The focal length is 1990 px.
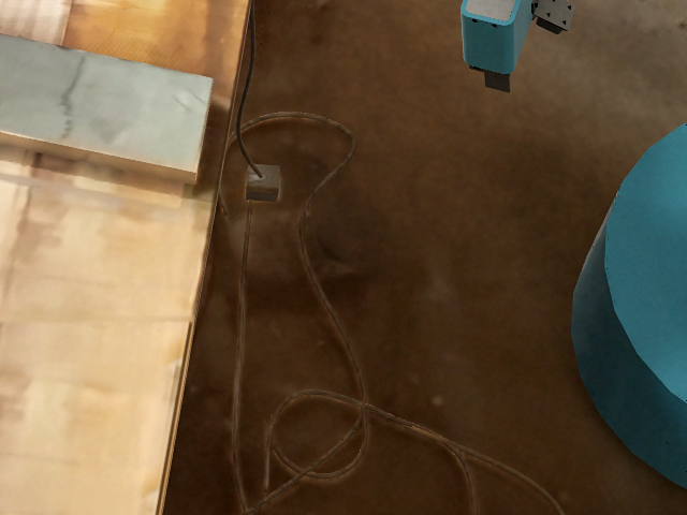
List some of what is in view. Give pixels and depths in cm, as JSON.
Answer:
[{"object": "grey board", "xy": [104, 104], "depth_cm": 203.1}]

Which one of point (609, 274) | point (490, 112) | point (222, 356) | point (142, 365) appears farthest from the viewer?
point (490, 112)

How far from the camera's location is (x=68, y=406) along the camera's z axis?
75.33 inches

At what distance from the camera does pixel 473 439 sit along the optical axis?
3.01 meters

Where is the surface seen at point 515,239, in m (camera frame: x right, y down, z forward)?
(0.274, -0.028, 3.174)

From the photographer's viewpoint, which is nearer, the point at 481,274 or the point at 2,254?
the point at 2,254

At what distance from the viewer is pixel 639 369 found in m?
2.80

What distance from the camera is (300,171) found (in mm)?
3191

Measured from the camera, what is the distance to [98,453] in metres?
1.90

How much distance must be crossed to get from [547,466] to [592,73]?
713 mm

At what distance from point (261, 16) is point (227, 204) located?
362 millimetres

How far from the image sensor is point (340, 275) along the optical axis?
311.3cm

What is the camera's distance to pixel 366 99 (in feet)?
10.71

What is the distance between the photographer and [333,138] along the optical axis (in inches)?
126.96

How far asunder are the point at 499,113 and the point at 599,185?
8.01 inches

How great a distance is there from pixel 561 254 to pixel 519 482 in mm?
397

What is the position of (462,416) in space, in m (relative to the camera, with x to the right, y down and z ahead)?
(0.180, 0.242, 3.024)

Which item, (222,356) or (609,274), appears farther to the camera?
(222,356)
